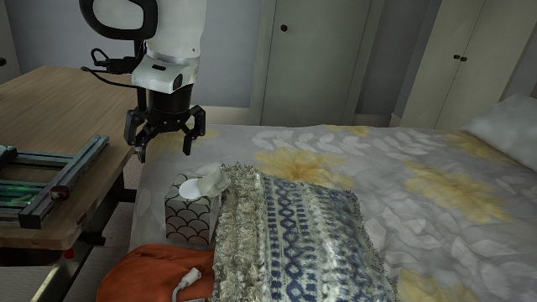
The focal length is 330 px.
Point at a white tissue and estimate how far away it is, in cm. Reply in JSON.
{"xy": [204, 184], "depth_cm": 83.3}
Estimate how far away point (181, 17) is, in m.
0.492
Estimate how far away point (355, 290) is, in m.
0.666
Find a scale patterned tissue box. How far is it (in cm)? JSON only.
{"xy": [183, 207], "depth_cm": 79.8}
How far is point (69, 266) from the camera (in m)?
1.390
